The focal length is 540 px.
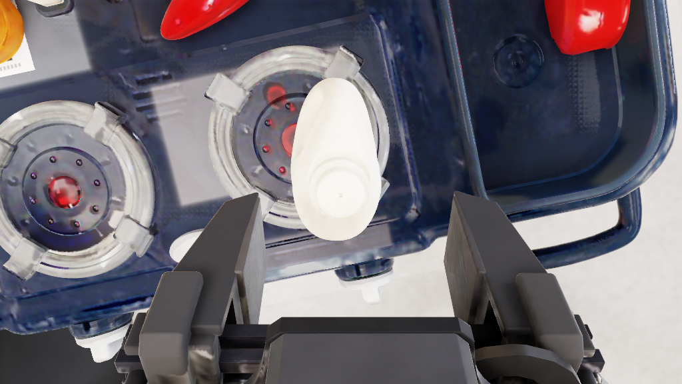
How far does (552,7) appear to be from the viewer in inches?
9.96

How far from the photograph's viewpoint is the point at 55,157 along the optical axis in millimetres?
243

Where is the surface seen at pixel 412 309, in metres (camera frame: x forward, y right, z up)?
(0.815, 0.108, -0.176)

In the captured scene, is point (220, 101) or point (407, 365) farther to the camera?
point (220, 101)

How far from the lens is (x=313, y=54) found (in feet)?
0.772

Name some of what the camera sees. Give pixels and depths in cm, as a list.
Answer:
- knob (368,283): 26.1 cm
- white bottle (333,117): 15.9 cm

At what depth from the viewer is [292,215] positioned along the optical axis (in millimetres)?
248

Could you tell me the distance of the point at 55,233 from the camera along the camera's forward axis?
0.250 m

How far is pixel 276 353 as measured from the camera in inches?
2.93

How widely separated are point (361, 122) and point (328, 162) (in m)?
0.023

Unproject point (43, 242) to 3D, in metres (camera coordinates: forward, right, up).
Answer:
(0.251, -0.138, -0.023)

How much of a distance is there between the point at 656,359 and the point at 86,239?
864 mm

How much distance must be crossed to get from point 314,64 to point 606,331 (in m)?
0.763

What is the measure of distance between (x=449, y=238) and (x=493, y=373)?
54 mm

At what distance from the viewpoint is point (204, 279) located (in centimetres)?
11.5

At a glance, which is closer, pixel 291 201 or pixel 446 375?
pixel 446 375

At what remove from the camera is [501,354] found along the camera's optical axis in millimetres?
95

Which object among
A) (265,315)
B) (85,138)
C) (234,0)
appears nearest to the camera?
(234,0)
